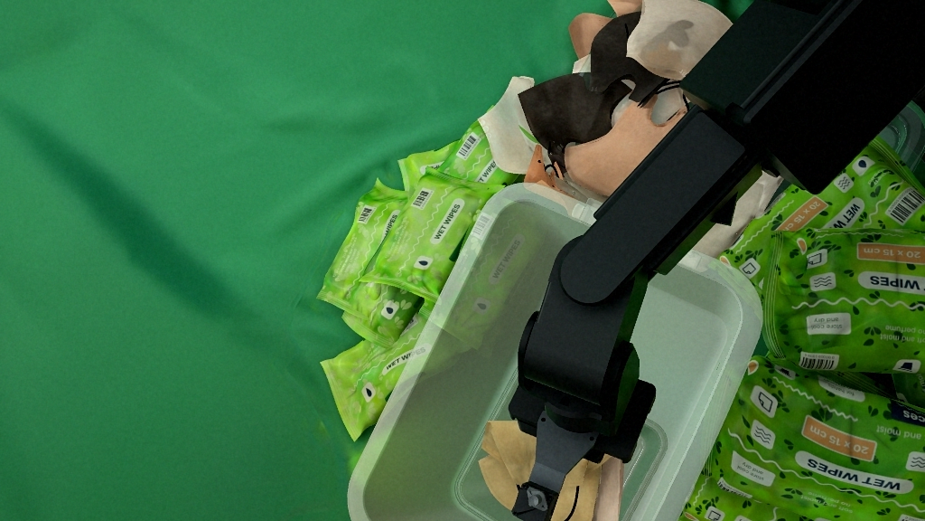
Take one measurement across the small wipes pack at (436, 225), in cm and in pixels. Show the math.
Actual size ≈ 12.9 cm
Edge pixels: (400, 287), (464, 179)
Apparent size = √((464 - 400)² + (287 - 179)²) = 126 px
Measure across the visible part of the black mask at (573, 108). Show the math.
Actual size ≈ 10.6 cm
Edge pixels: (530, 129), (625, 84)
Apparent size = √((625 - 530)² + (129 - 84)²) = 105 px
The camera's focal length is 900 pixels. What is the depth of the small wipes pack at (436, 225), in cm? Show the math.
Distance = focal length · actual size / apparent size = 900 · 12.9 / 126 = 92.1 cm
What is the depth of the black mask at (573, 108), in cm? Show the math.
Distance = focal length · actual size / apparent size = 900 · 10.6 / 105 = 90.9 cm
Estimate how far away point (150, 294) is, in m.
1.053
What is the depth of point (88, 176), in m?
1.115
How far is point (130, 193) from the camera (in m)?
1.090
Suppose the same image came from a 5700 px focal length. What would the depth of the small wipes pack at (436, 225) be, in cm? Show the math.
Distance = focal length · actual size / apparent size = 5700 · 12.9 / 126 = 583.6 cm
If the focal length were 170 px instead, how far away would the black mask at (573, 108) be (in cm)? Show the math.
Distance = focal length · actual size / apparent size = 170 · 10.6 / 105 = 17.2 cm
